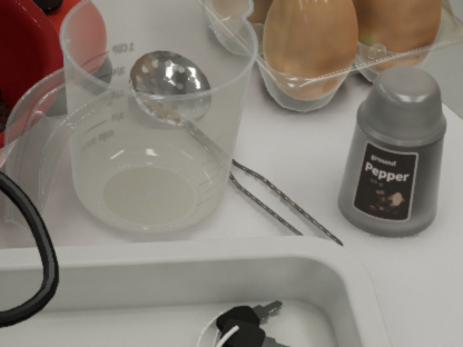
The estimated width of the grey shaker at pixel column 394, row 199 is 41mm.
The longest measurement of the grey shaker at pixel column 394, row 199 is around 77mm.
Measured point to point, the grey shaker at pixel column 394, row 199 and the clear measuring cup at pixel column 180, row 99 are 119mm apart.
